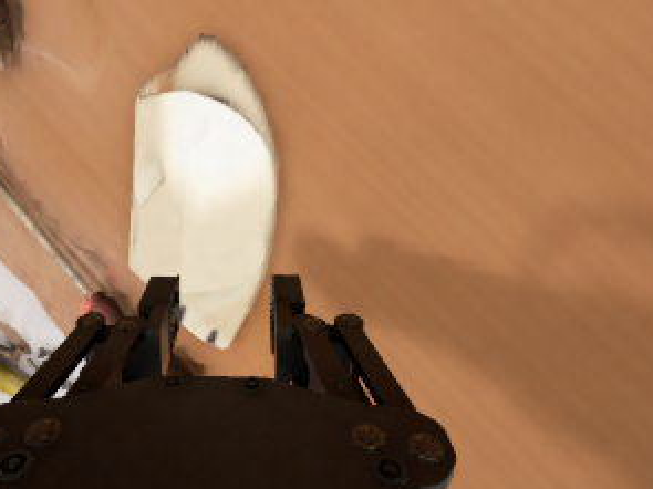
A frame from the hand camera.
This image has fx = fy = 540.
- Depth comparison between the spot at pixel (167, 319) and the long screwdriver at (102, 306): which is farther?
= long screwdriver at (102, 306)
- How much distance separates the camera from the spot at pixel (253, 204) (millimetres)?
= 231
- Could you work out the distance between the spot at pixel (280, 215) and the long screwdriver at (102, 306) (millimetres)?
= 121
